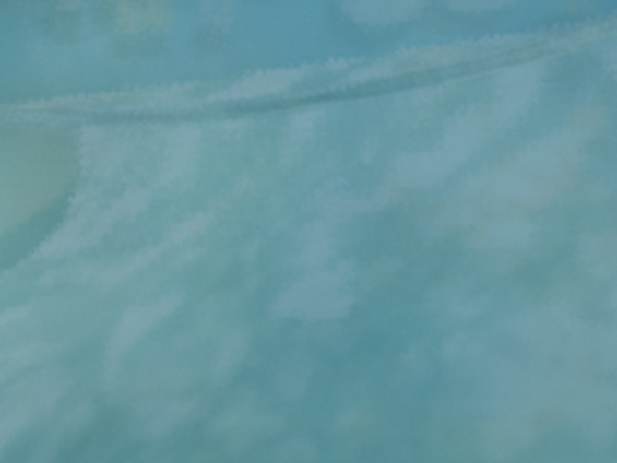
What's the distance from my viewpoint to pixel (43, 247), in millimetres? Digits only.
253

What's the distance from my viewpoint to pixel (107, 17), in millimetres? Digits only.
223

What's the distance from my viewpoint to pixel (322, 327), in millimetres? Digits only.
240

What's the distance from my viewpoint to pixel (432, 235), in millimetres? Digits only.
223

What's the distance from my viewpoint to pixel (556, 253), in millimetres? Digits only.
217

